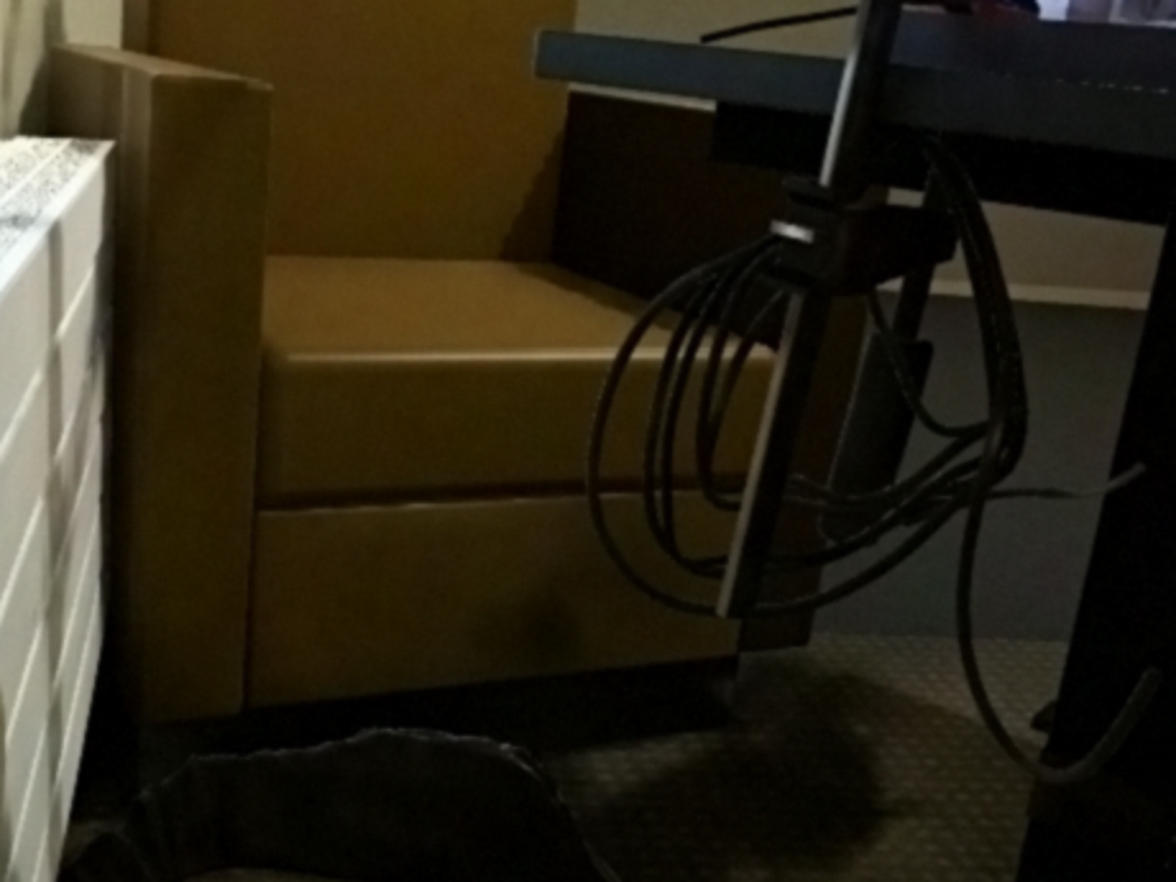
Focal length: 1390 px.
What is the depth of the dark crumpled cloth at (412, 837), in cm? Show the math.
True size: about 42.0 cm
Edges: (130, 805), (603, 859)
Apparent size = sqrt((603 - 130)^2 + (859 - 805)^2) = 476 px
Depth = focal length * true size / apparent size = 1390 * 42.0 / 476 = 122.6 cm
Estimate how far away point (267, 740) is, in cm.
138.4
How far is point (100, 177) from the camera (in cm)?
109.6
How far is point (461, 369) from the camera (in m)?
1.292
